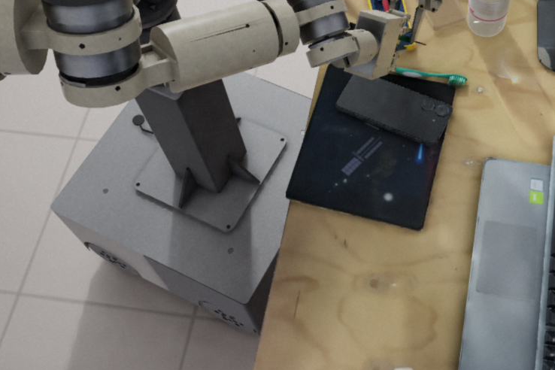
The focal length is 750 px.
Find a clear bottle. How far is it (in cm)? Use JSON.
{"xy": [493, 14], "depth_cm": 120.9}
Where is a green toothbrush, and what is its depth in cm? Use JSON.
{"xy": [457, 81], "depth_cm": 121.0}
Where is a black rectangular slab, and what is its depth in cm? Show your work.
Location: (379, 108)
Opposite edges: (345, 86), (444, 126)
Size in the image = √((444 - 345)² + (126 - 86)²) = 107 px
True size ≈ 17.3 cm
Distance = focal length × true size / size in the image = 750 × 17.3 / 107 = 121.3 cm
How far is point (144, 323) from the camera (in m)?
1.817
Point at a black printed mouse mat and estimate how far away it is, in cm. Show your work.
Location: (359, 177)
Opposite edges: (306, 130), (435, 173)
Size in the image = √((435 - 306)² + (173 - 130)²) = 136 px
True size ≈ 21.4 cm
Distance = focal length × true size / size in the image = 750 × 21.4 / 136 = 118.0 cm
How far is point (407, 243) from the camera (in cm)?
108.7
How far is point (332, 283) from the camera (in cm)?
106.2
